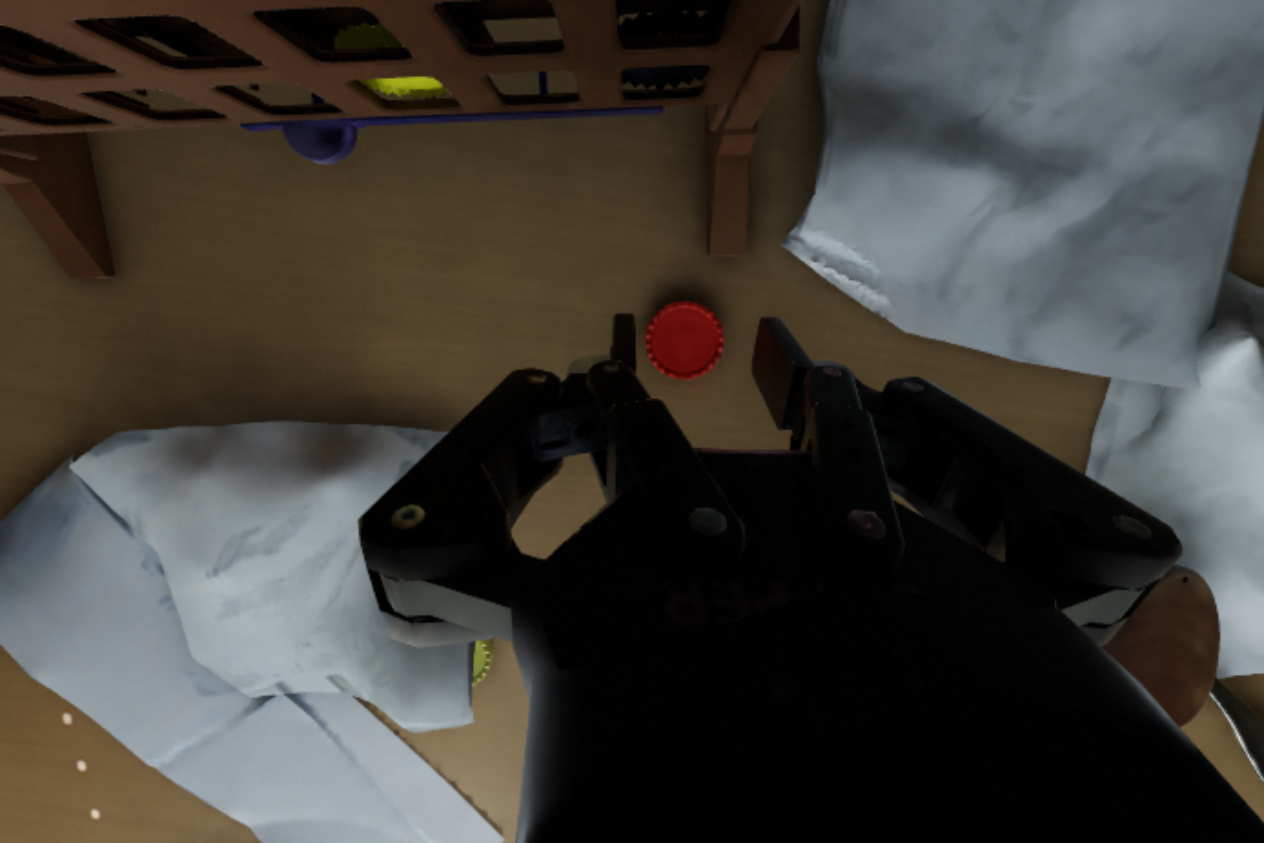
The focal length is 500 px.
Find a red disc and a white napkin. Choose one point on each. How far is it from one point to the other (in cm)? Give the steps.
Red disc: pixel (691, 343), depth ≈ 20.7 cm
White napkin: pixel (1124, 97), depth ≈ 18.8 cm
Difference in the image plane ≈ 18.5 cm
Depth difference = 20.7 − 18.8 = 1.9 cm
Straight-line distance = √(difference in the image plane² + depth difference²) = √(18.5² + 1.9²) = 18.6 cm
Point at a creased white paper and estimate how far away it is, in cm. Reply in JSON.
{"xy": [319, 785], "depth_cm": 25.0}
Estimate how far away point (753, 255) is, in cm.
20.5
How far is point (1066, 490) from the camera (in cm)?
9.2
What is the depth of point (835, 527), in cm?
7.8
